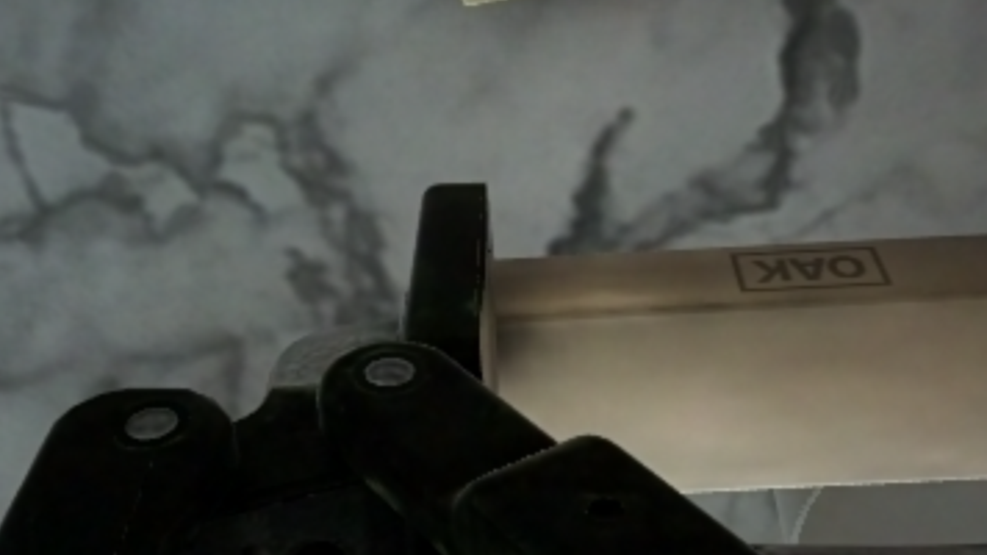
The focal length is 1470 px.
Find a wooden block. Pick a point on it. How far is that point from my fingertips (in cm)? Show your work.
Where the fingertips would meet: at (796, 215), depth ~ 17.3 cm
Wooden block: at (716, 409), depth ~ 16.6 cm
Forward = object depth - fingertip depth = 16.6 - 17.3 = -0.7 cm
Right of the fingertips ~ -1.0 cm
Down from the fingertips ~ 2.2 cm
Distance = sqrt(forward**2 + right**2 + down**2) = sqrt((-0.7)**2 + (-1.0)**2 + 2.2**2) = 2.5 cm
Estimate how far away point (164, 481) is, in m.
0.108
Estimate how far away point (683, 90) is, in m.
0.243
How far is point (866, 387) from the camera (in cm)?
16.5
